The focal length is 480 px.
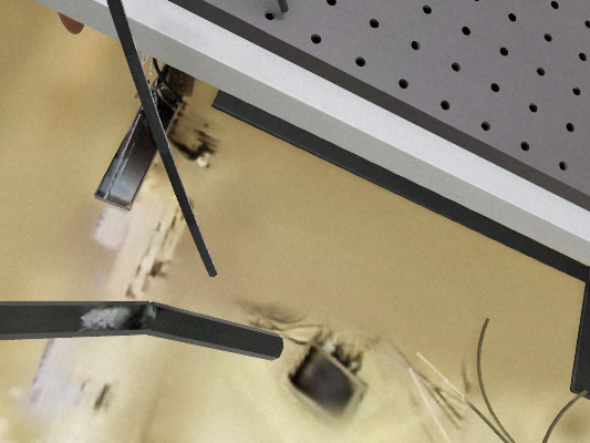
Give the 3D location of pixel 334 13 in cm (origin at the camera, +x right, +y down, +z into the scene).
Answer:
(2.4, -12.6, 29.4)

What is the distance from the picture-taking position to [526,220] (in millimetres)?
335

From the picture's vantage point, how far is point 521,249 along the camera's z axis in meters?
1.153

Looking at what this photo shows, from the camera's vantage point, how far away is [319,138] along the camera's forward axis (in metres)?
1.057

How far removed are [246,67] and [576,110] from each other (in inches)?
8.87

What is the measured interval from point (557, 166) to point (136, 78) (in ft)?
0.902

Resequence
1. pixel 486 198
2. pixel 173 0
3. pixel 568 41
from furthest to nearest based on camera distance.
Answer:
pixel 568 41 → pixel 486 198 → pixel 173 0

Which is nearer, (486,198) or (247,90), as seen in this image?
(247,90)

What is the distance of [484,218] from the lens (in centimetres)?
114.1

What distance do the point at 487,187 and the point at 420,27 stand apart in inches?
4.39

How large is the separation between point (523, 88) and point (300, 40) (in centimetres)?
15.4

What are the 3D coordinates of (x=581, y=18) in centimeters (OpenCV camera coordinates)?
(20.7, -14.7, 35.9)

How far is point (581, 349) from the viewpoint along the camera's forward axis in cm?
113.2

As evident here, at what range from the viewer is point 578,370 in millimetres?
1115

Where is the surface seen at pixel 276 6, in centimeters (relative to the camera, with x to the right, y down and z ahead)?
(-1.1, -12.6, 28.2)

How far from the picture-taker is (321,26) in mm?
289

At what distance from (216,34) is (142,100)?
0.469ft

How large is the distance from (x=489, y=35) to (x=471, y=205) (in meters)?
0.113

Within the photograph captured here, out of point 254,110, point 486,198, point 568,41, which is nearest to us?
point 486,198

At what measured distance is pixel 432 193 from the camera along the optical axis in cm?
111.4

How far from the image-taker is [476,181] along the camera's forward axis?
1.037ft

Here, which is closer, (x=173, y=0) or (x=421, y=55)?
(x=173, y=0)

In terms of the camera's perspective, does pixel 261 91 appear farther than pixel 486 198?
No
